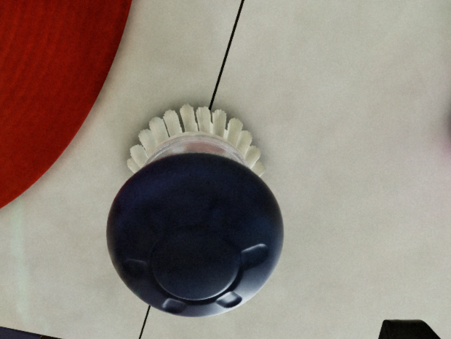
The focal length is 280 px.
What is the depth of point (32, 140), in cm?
14.7
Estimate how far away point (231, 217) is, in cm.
7.7
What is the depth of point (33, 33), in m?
0.13
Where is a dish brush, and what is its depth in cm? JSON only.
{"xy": [227, 238], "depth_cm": 7.7}
